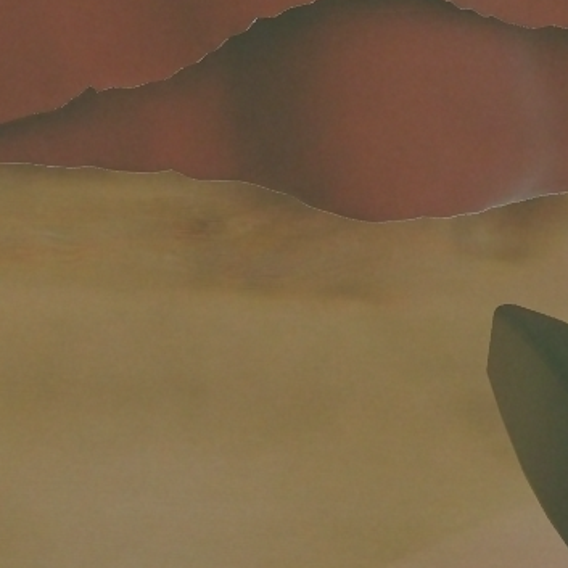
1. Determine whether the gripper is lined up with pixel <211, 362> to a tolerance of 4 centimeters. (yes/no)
No
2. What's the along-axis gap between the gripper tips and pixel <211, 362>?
Approx. 9.2 centimeters
